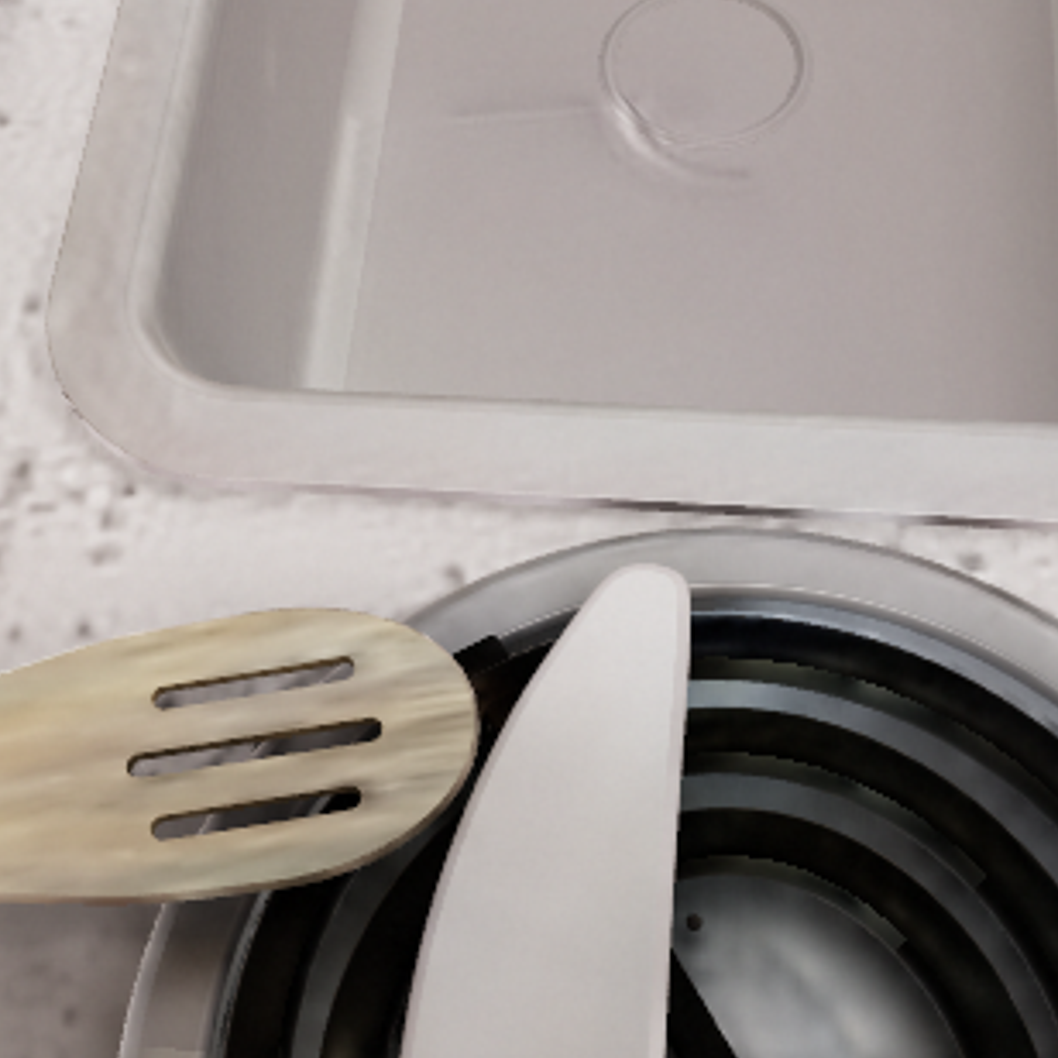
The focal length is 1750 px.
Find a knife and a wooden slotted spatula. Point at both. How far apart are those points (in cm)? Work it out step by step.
Knife: at (589, 778), depth ≈ 18.1 cm
Wooden slotted spatula: at (66, 815), depth ≈ 18.5 cm
Gap in the image plane ≈ 5.5 cm
Depth gap = 18.5 - 18.1 = 0.4 cm
Distance = √(gap in the image plane² + depth gap²) = √(5.5² + 0.4²) = 5.5 cm
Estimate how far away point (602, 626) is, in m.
0.190
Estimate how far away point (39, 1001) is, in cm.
19.9
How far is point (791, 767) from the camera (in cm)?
18.7
